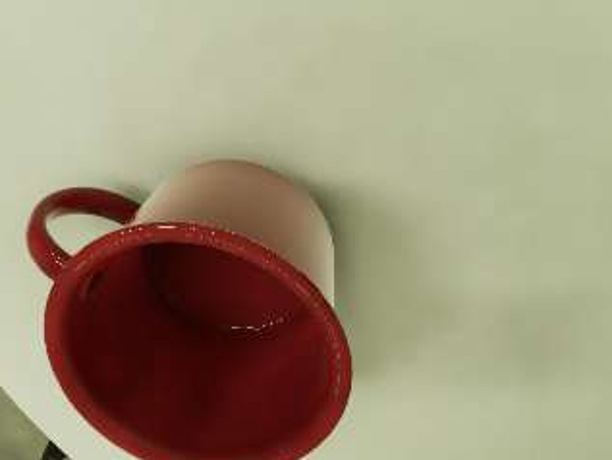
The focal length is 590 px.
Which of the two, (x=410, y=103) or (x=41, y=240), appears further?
(x=410, y=103)

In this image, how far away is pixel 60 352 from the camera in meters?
0.167

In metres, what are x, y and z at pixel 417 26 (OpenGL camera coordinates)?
(0.041, 0.073, -0.200)

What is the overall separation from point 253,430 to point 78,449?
0.523ft

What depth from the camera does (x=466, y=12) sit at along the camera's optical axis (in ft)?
0.646

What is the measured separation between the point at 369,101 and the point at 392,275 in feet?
0.240

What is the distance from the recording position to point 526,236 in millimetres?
231

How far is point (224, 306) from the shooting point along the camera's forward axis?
0.246m

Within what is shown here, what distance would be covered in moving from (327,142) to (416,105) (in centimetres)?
3.6

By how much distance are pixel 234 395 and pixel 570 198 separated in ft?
0.503

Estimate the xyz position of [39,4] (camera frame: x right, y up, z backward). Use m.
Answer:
(-0.107, 0.086, -0.203)

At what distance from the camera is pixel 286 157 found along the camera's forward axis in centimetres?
22.2

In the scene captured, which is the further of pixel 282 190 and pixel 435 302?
pixel 435 302

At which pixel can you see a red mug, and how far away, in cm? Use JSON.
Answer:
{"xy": [151, 345], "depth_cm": 21.9}

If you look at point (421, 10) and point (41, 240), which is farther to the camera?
point (421, 10)

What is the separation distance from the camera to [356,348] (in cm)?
25.6

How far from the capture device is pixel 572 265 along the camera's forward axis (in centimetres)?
23.6

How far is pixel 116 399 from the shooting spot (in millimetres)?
185
